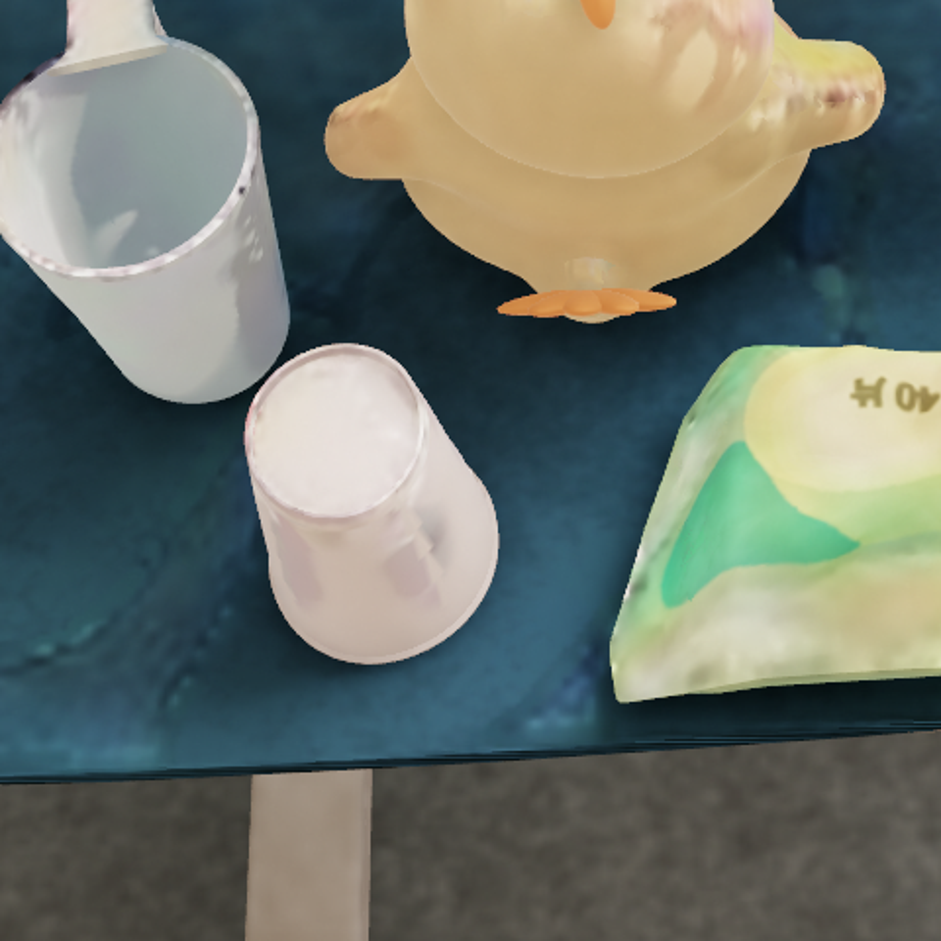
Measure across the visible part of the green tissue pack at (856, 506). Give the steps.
True size ≈ 10.3 cm
Edges: (856, 345), (856, 680)
Apparent size = 680 - 345 = 335 px
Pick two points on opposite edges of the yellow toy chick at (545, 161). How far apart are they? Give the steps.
True size ≈ 14.4 cm
Edges: (331, 161), (807, 161)
Apparent size = 807 - 331 = 476 px
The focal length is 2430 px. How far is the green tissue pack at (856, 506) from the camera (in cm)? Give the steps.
Distance from the camera = focal length * true size / apparent size = 2430 * 10.3 / 335 = 74.7 cm
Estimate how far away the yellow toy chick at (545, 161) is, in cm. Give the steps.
Distance from the camera = focal length * true size / apparent size = 2430 * 14.4 / 476 = 73.5 cm
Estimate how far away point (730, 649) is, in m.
0.696
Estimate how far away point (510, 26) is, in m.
0.615
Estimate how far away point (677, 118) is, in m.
0.642
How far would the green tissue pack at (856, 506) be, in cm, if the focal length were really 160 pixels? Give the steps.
Distance from the camera = focal length * true size / apparent size = 160 * 10.3 / 335 = 4.9 cm
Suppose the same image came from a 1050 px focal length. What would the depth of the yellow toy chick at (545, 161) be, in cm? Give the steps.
Distance from the camera = focal length * true size / apparent size = 1050 * 14.4 / 476 = 31.8 cm
